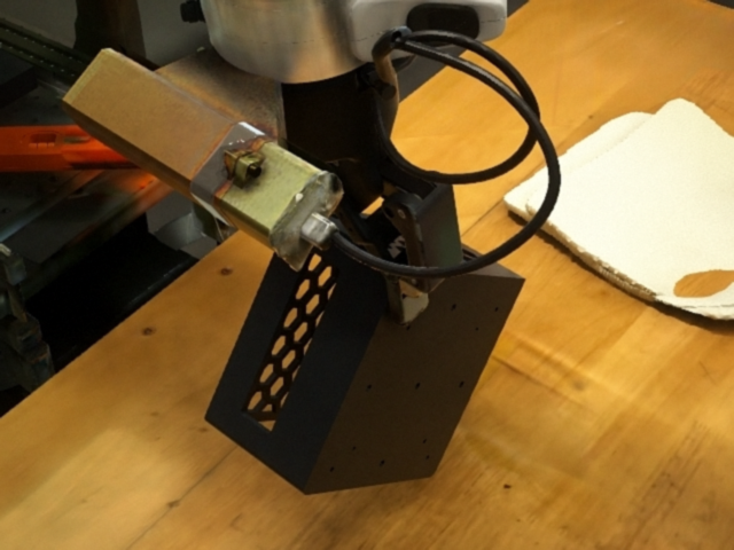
Checking: how far is the black basket at column 373, row 379 from my camera right now? Use centimeters. Return JSON.

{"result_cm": 74.9}

Pixel column 126, row 237 from the black basket at column 373, row 379, distance? Use centimeters. Return JSON.

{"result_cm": 66.0}

Depth-wise, which is further back, pixel column 481, row 62 or pixel column 145, row 323? Return JSON.

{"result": "pixel column 481, row 62"}

Distance from camera: which is greater, pixel column 126, row 237 or pixel column 460, row 425? Return JSON.

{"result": "pixel column 126, row 237"}

Please tell me the depth of pixel column 267, row 177 as seen from the camera. Use centimeters. Return JSON.

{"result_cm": 56.5}

Please determine how far apart pixel column 267, row 177 and pixel column 145, row 323 are. Use centimeters. Return JSON.

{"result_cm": 46.5}

